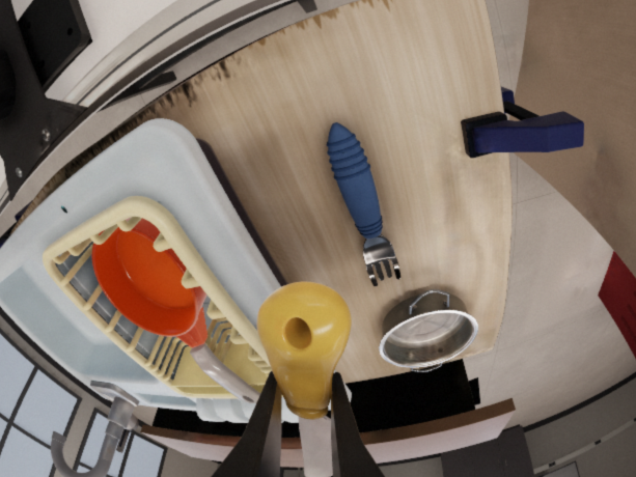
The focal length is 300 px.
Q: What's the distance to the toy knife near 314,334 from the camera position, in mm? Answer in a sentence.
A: The distance between the camera and the toy knife near 314,334 comes out to 70mm.
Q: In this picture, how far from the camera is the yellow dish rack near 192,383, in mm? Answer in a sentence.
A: The depth of the yellow dish rack near 192,383 is 220mm.
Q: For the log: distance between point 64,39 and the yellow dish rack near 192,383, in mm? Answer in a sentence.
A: The distance separating point 64,39 and the yellow dish rack near 192,383 is roughly 289mm.
